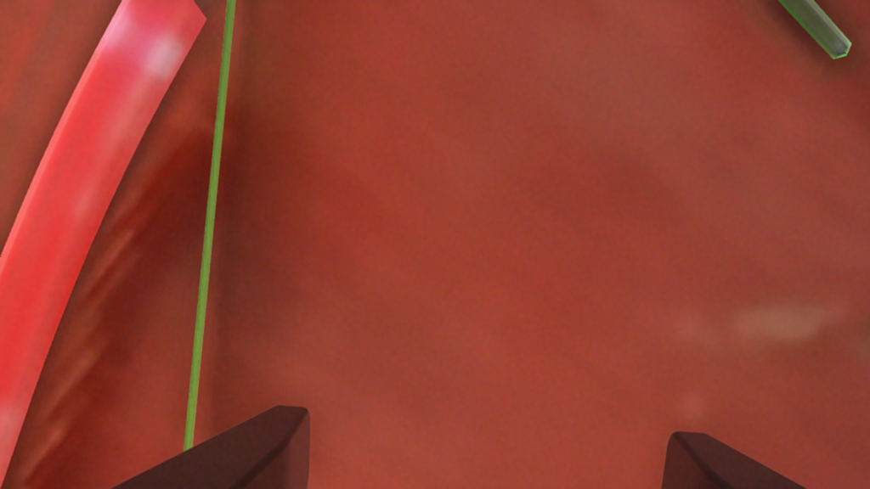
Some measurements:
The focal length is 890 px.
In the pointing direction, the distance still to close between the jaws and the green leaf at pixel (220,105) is 0.04 m.
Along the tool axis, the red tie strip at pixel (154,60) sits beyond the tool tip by 0.03 m.
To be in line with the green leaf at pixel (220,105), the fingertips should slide 0.04 m to the left.
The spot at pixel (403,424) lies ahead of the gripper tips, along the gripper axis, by 0.03 m.
